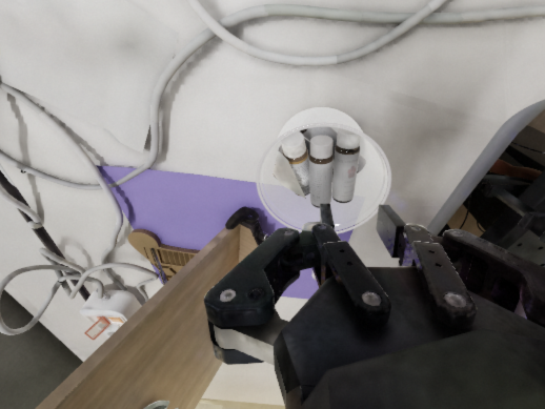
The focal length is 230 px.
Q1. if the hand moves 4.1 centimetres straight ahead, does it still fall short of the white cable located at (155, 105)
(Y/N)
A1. Y

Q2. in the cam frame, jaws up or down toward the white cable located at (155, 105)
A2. up

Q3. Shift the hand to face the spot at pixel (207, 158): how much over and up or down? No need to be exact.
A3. left 15 centimetres / up 2 centimetres

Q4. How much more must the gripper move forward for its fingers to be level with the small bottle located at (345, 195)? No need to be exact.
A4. about 7 centimetres

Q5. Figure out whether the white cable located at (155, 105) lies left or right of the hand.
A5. left

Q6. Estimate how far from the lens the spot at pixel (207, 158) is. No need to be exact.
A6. about 27 centimetres

